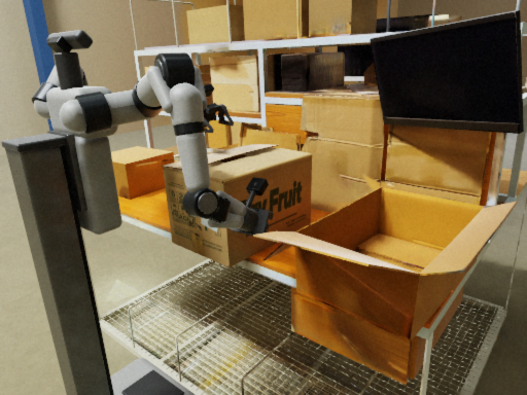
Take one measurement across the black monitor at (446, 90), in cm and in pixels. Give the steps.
True size ≈ 28.3 cm
Endpoints: (445, 23), (448, 128)
Size in pixels = √((448 − 445)² + (128 − 23)²) = 105 px
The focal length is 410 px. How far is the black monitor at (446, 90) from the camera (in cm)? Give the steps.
Distance = focal length × true size / size in pixels = 410 × 28.3 / 105 = 110.5 cm
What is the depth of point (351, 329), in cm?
112.0
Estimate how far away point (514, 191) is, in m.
1.61
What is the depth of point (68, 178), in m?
1.11
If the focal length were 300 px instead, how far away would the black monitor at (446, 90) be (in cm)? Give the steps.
Distance = focal length × true size / size in pixels = 300 × 28.3 / 105 = 80.9 cm
